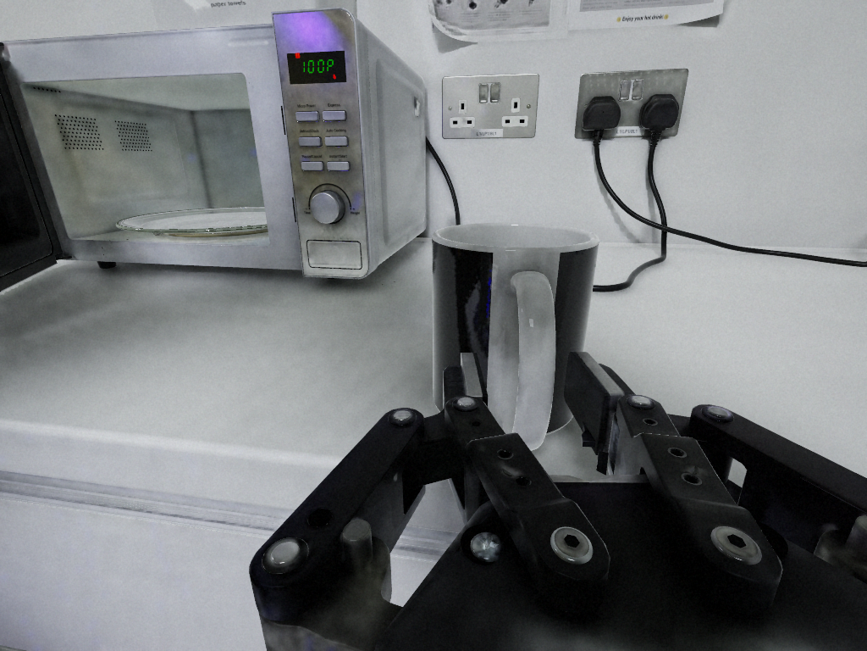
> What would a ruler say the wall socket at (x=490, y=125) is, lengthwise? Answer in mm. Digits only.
146
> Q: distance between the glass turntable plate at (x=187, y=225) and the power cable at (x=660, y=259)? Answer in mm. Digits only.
642
